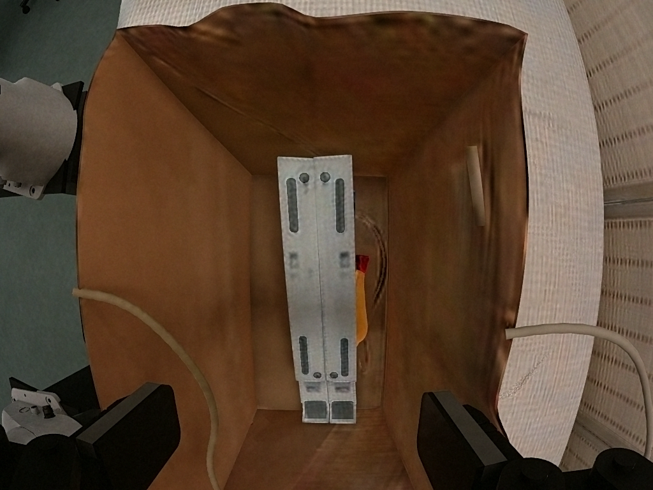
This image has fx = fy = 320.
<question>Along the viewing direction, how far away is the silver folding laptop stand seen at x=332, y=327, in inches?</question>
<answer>approx. 11.4 inches</answer>
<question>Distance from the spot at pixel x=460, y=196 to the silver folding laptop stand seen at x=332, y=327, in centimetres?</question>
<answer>approx. 18.8 centimetres</answer>
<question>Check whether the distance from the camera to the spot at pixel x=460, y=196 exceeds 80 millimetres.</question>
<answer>yes</answer>
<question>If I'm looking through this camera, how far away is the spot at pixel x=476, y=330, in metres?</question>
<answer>approx. 0.108 metres</answer>
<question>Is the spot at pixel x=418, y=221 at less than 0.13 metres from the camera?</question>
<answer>no</answer>
